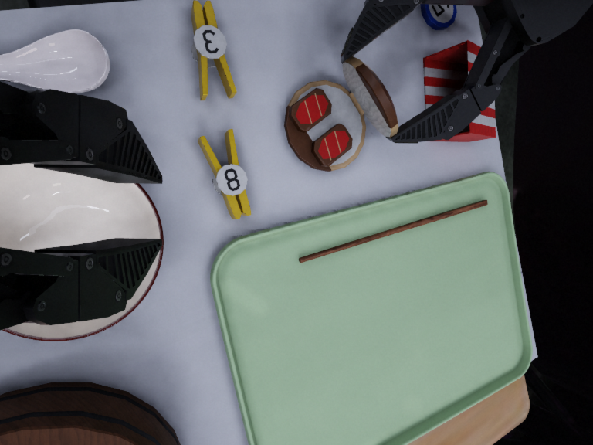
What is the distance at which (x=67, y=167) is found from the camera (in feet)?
0.438

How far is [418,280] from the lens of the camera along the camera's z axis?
391mm

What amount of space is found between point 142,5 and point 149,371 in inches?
11.85

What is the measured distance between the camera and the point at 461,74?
0.407 metres

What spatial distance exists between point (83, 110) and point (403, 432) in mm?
427

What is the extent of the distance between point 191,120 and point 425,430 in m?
0.405

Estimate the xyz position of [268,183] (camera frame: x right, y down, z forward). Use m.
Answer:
(-0.026, -0.036, 0.323)

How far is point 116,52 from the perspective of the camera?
0.272 meters

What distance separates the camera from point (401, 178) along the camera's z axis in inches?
15.02

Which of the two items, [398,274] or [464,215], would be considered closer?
[398,274]

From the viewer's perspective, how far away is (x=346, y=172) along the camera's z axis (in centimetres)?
35.5

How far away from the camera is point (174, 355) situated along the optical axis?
0.296m

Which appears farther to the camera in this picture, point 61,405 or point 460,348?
point 460,348

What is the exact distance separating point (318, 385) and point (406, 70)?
344mm

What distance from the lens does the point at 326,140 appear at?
0.327 meters

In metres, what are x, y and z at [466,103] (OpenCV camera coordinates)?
(0.146, -0.102, 0.300)

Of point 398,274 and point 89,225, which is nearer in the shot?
point 89,225
